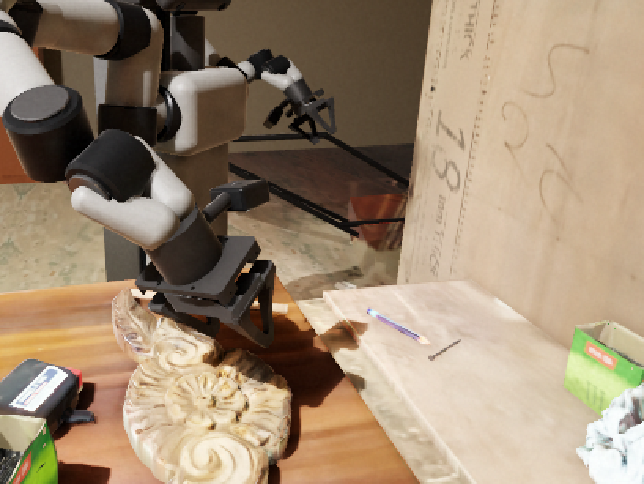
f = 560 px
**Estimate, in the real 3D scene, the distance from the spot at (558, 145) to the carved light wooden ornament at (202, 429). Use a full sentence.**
In the real scene, the spot at (558, 145) and the carved light wooden ornament at (202, 429) are separated by 53.1 centimetres, point to point.

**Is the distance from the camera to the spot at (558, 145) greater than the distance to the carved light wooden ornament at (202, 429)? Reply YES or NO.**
YES

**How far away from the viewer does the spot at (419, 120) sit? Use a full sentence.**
Along the camera's viewing axis, the spot at (419, 120) is 100.5 centimetres out.

